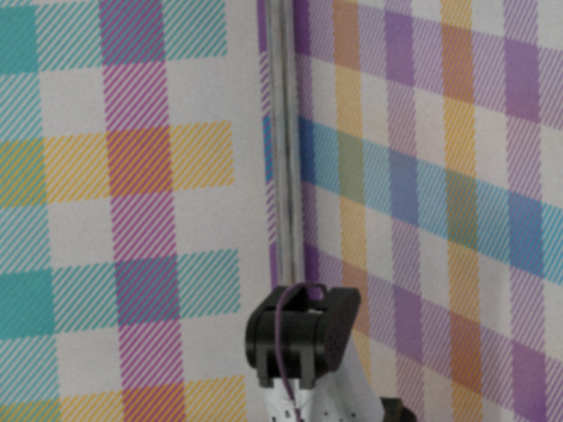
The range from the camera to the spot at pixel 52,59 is 3.66 m.
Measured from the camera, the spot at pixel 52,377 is 3.71 m away.
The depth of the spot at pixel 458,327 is 3.34 m.
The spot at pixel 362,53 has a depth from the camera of 3.54 m.
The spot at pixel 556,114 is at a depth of 3.03 m.
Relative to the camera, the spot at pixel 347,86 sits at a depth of 3.60 m.
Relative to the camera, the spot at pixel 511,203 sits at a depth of 3.16 m.
